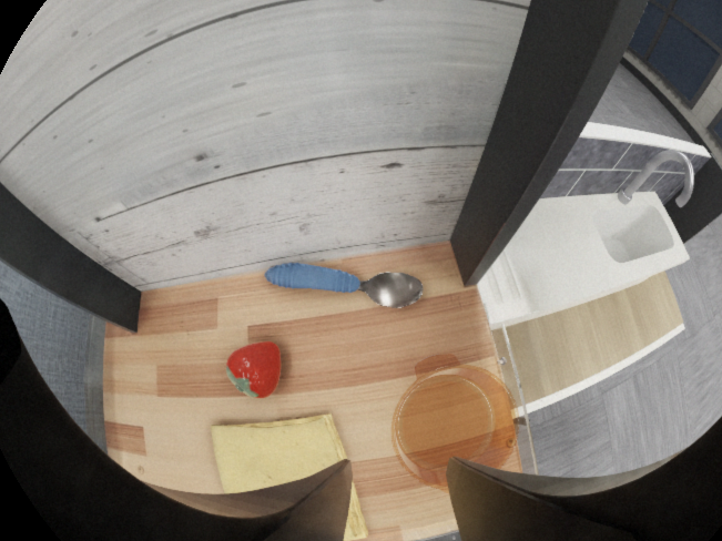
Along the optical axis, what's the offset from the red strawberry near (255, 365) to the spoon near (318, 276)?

approx. 0.043m

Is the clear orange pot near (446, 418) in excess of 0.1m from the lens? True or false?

true

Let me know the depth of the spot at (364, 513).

approx. 0.173m

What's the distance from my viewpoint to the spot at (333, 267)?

approx. 0.259m

